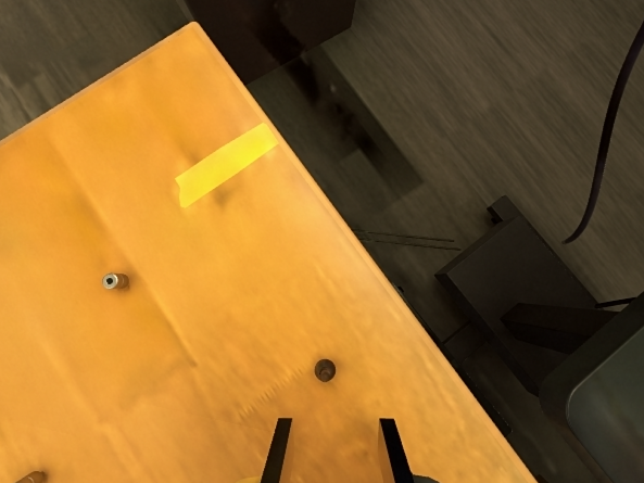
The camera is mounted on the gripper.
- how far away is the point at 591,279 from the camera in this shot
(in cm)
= 88.6
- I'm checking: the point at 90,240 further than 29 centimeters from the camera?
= nope
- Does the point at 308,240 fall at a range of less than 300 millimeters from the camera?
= yep
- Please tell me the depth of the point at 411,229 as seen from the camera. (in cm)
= 94.0
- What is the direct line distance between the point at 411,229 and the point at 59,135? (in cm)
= 91.6
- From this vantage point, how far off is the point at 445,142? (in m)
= 1.000
